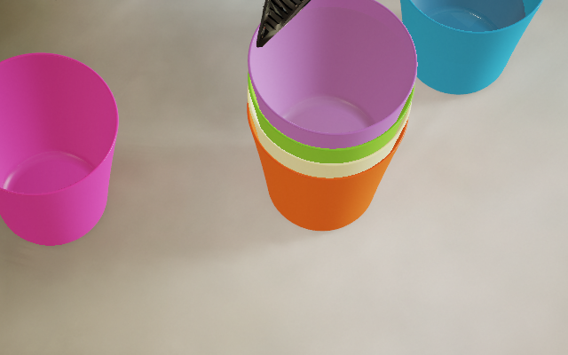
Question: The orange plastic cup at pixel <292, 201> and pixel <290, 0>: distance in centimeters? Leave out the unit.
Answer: 13.6

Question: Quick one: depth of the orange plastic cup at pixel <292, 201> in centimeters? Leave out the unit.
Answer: 86.5

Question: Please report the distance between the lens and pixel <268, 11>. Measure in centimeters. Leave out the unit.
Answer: 76.6

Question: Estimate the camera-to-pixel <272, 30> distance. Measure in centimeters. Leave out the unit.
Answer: 77.0

